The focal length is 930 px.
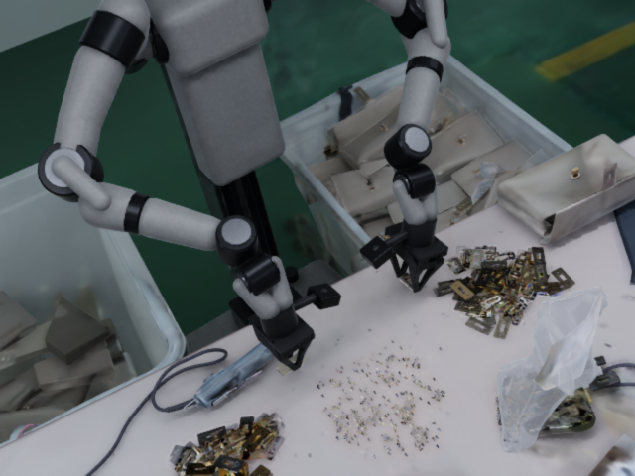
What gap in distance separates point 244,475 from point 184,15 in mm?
757

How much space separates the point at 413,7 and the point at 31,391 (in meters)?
1.37

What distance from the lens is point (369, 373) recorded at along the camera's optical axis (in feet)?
5.11

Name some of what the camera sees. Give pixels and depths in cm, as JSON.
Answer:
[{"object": "beige box", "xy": [580, 177], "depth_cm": 173.7}]

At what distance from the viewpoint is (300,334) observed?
146.9cm

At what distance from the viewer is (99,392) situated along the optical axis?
8.049 feet

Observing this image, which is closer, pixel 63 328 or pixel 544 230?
pixel 544 230

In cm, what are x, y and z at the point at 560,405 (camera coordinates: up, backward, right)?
(-25.8, -143.3, 37.5)

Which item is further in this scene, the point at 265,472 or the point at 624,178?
the point at 624,178

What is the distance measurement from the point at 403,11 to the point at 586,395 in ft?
2.38

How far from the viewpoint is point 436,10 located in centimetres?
161.7

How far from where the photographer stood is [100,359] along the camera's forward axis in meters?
2.32

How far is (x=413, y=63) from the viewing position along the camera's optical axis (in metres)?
1.61

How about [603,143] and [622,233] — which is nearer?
[622,233]

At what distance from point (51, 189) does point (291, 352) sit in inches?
17.59

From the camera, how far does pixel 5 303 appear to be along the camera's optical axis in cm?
239.3

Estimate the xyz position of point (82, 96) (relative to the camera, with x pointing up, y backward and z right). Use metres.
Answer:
(0.219, -1.443, -0.363)

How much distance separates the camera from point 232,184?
202.1cm
